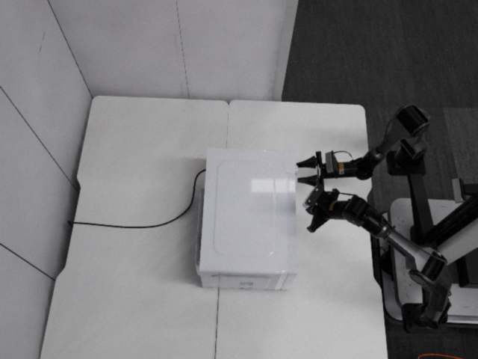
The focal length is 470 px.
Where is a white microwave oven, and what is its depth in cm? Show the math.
Pixel: (235, 250)
Edge pixels: (245, 288), (248, 148)
Apparent span = √((248 - 245)² + (288 - 148)²) = 140 px
Physical span ≈ 48.6 cm
Depth = focal length · physical span / apparent span = 470 · 48.6 / 140 = 163.2 cm
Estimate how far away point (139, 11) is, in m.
1.607
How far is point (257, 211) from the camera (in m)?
1.564
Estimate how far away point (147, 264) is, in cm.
174.3
